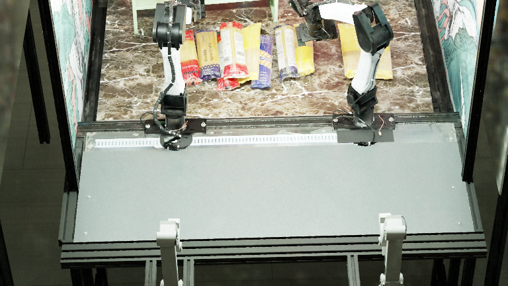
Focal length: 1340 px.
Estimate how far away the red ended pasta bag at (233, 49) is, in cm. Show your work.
Real size ~ 7.4 cm
Endpoints: (222, 51), (244, 49)
Size in pixels = sqrt((244 - 222)**2 + (51 - 49)**2) = 22 px
Depth = focal length * real size / size in pixels = 1340 * 7.4 / 22 = 450.7 cm
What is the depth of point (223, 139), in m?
4.283
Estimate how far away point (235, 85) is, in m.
4.448
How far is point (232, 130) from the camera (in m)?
4.314
